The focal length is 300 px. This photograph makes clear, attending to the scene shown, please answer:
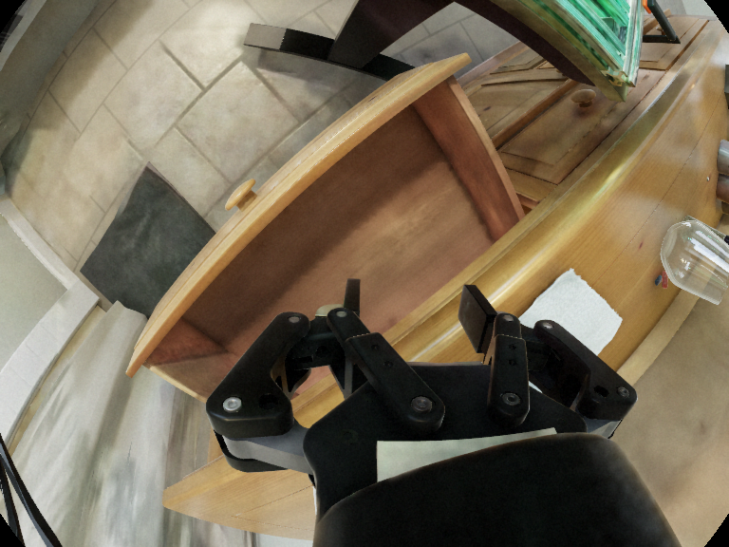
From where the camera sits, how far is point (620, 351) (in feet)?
1.144

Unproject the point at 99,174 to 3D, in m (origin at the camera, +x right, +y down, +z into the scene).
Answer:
(-0.954, -0.357, 0.741)

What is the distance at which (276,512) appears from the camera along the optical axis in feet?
1.048

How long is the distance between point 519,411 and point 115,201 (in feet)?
4.057

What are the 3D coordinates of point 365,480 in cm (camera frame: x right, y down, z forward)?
(0.0, 4.4, 5.4)

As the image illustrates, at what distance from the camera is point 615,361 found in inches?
14.16

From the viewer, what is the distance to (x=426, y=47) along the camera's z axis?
823mm

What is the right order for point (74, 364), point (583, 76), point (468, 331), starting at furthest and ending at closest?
point (74, 364)
point (583, 76)
point (468, 331)

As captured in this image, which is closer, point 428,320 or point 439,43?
point 428,320

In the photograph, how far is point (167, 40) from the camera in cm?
61.3

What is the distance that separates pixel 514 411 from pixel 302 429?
2.22 inches

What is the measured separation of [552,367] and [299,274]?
0.371m

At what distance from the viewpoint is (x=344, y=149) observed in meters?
0.239

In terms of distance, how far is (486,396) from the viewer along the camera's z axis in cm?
8.0

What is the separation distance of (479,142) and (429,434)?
30.0 cm

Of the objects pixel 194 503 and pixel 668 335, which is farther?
pixel 668 335

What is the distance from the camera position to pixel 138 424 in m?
0.694
